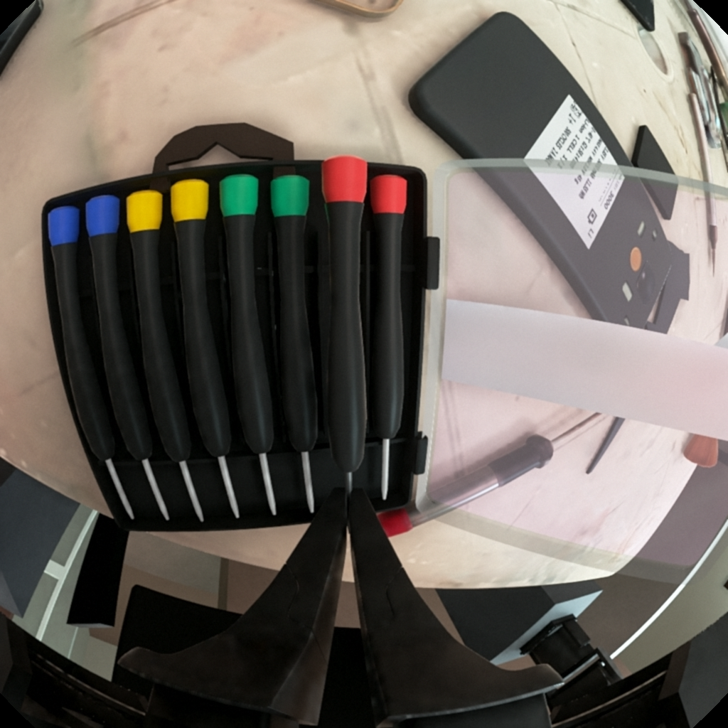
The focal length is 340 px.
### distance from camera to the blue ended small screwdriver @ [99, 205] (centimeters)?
6.4

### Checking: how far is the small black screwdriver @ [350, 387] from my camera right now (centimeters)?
8.2

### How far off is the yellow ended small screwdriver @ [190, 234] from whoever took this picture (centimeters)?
7.6

